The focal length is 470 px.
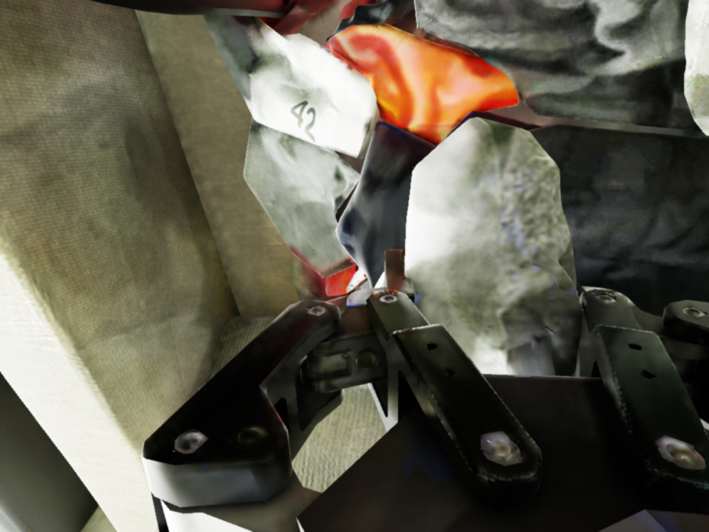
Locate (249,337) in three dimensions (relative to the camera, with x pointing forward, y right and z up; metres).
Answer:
(0.628, -0.141, -0.095)

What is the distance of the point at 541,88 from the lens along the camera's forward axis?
0.33 m

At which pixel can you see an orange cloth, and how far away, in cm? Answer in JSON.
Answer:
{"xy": [406, 97], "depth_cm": 35.6}

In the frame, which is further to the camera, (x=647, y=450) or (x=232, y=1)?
(x=232, y=1)

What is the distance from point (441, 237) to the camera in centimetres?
13.1

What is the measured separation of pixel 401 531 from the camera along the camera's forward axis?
0.06 meters

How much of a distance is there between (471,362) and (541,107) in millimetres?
300

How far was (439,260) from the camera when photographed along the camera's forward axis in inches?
5.23

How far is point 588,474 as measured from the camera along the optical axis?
71 mm

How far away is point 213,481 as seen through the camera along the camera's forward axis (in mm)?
72

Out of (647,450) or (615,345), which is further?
(615,345)

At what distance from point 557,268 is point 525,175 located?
0.083 feet

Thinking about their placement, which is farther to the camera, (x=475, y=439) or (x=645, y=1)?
(x=645, y=1)

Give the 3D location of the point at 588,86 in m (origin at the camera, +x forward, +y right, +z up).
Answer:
(0.334, 0.167, 0.127)

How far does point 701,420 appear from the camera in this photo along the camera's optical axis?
0.11 metres

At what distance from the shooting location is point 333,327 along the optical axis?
0.372ft

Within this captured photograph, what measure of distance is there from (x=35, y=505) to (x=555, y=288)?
835 mm

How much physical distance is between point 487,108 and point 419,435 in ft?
1.02
